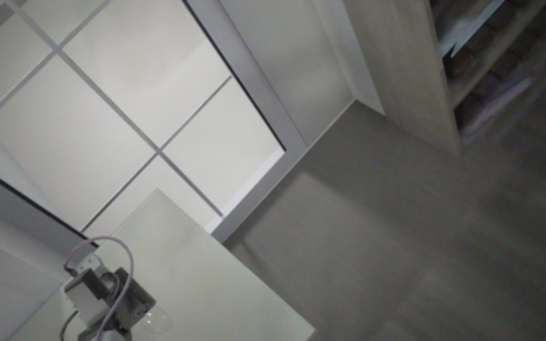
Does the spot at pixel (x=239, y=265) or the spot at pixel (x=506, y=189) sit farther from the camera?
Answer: the spot at pixel (x=506, y=189)
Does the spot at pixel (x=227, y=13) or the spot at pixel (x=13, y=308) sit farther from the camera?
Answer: the spot at pixel (x=227, y=13)
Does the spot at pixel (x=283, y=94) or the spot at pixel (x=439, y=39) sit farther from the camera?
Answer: the spot at pixel (x=283, y=94)
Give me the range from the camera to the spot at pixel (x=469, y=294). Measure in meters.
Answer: 1.88 m
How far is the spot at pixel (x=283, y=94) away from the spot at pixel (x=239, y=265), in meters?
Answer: 0.90 m
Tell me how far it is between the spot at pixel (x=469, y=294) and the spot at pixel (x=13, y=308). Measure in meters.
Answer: 1.29 m
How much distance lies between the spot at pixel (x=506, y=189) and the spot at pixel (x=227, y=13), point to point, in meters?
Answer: 1.05 m
